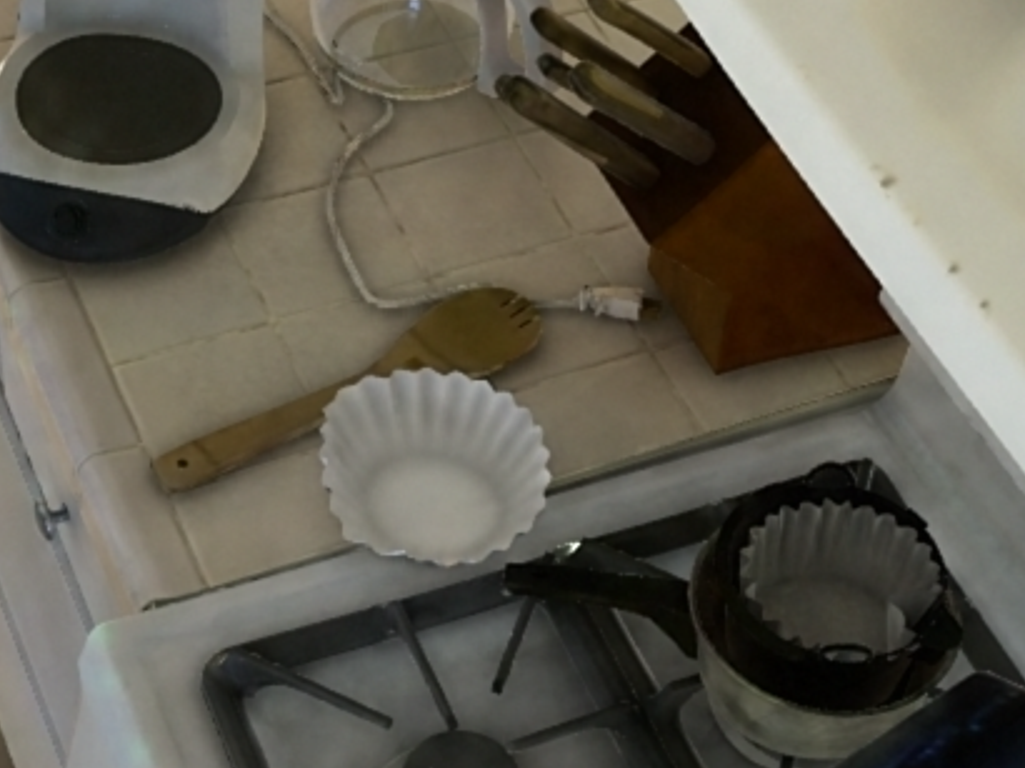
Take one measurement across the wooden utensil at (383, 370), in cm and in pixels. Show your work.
True size ≈ 27.9 cm
Edges: (150, 464), (537, 309)
Size in the image = sqrt((537 - 150)^2 + (464 - 309)^2) = 417 px
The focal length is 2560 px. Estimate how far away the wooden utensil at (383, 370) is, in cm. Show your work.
Depth = focal length * true size / size in the image = 2560 * 27.9 / 417 = 171.3 cm
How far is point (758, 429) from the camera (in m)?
1.68
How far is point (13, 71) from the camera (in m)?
1.77
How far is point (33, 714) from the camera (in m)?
2.14
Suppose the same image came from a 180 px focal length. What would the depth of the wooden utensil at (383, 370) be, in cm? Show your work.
Depth = focal length * true size / size in the image = 180 * 27.9 / 417 = 12.0 cm
